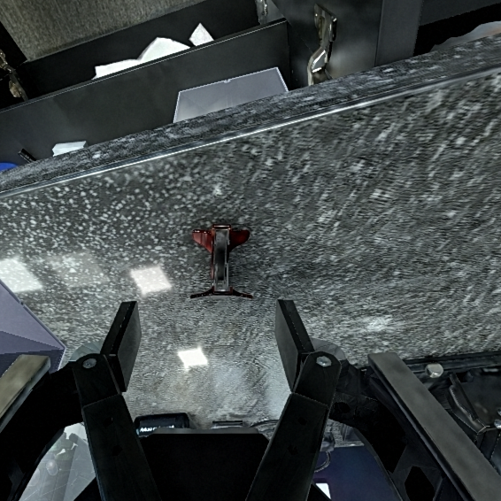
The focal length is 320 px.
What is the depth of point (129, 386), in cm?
38.5
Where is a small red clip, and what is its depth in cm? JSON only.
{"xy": [218, 248], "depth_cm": 20.6}
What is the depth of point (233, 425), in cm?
47.0
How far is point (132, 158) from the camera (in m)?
0.17
